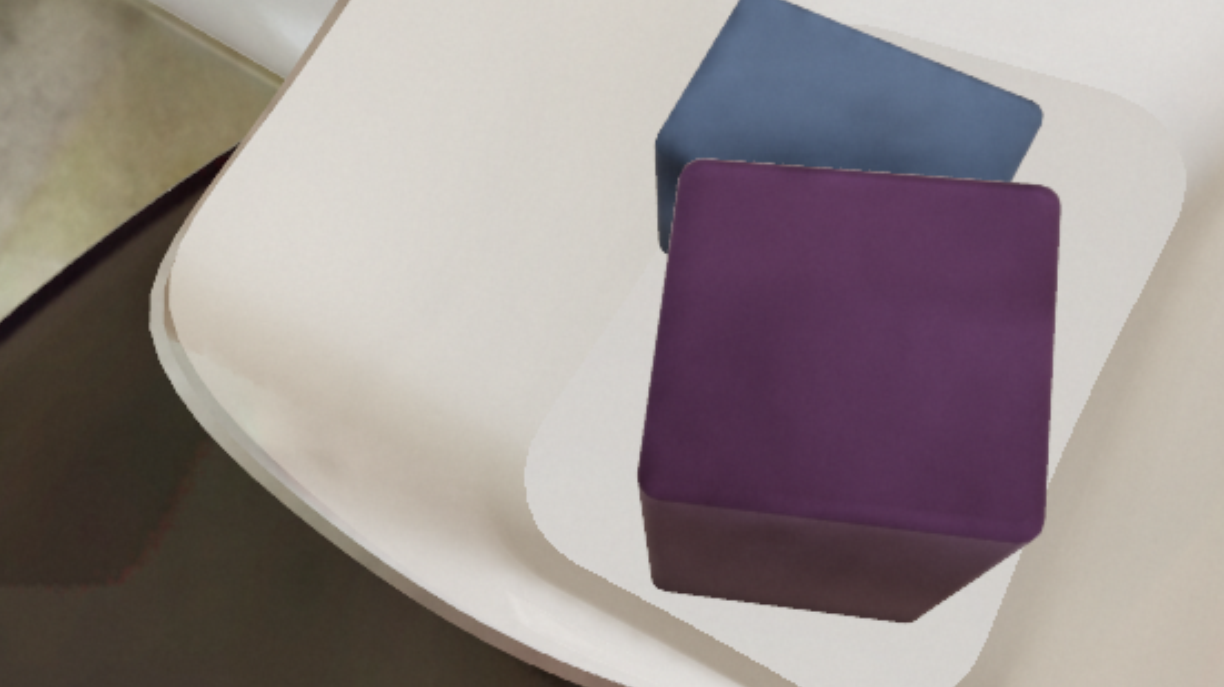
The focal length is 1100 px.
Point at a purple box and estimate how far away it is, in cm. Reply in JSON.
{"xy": [887, 447], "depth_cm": 16.7}
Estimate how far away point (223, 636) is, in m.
0.27
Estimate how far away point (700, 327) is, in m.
0.17
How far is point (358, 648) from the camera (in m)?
0.27
